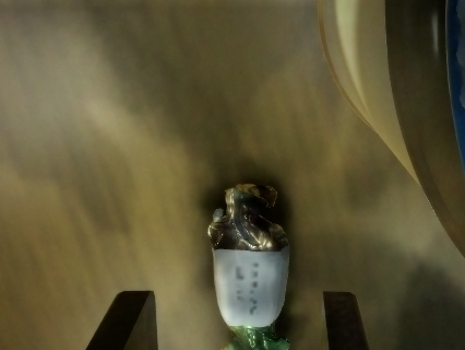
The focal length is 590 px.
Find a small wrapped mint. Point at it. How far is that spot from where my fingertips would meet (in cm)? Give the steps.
Where the fingertips would meet: pixel (236, 329), depth ≈ 12.6 cm
Small wrapped mint: pixel (264, 252), depth ≈ 14.8 cm
Forward = object depth − fingertip depth = 14.8 − 12.6 = 2.2 cm
Right of the fingertips ≈ 0.5 cm
Down from the fingertips ≈ -1.3 cm
Total distance = √(forward² + right² + down²) = √(2.2² + 0.5² + (-1.3)²) = 2.6 cm
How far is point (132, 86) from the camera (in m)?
0.149
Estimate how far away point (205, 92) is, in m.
0.149
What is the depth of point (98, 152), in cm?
15.4
